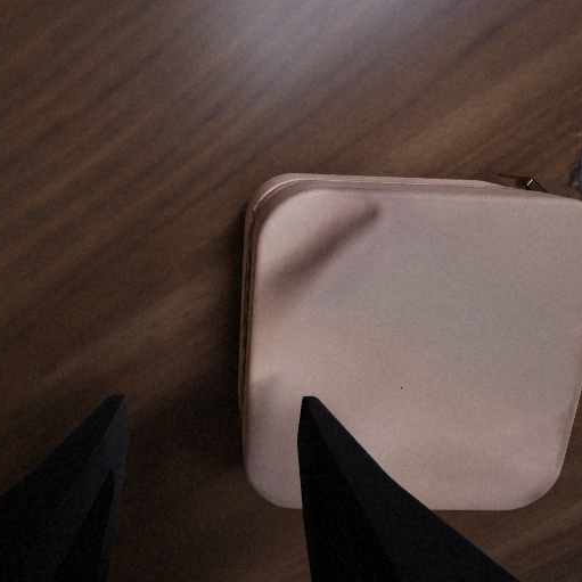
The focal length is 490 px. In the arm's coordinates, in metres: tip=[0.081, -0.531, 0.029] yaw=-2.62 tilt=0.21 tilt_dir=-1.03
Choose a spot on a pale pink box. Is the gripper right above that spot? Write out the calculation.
Pale pink box: at (461, 305)
Where the gripper would land: (218, 299)
Offset right in the picture ~ 0.066 m
Offset up in the picture ~ 0.018 m
Picture right, in the arm's axes = (cos(yaw), sin(yaw)) = (cos(-2.62), sin(-2.62)) = (-0.867, -0.498)
Picture up, in the arm's axes = (-sin(yaw), cos(yaw)) = (0.498, -0.867)
Move = offset right * picture right + offset up * picture up = 0.066 * (-0.867, -0.498) + 0.018 * (0.498, -0.867) = (-0.048, -0.048) m
Target = tip + move = (0.081, -0.531) + (-0.048, -0.048) = (0.033, -0.579) m
Distance to move = sqrt((-0.048)**2 + (-0.048)**2) = 0.068 m
Lined up (within 0.02 m)? 0.068 >= 0.02, so no
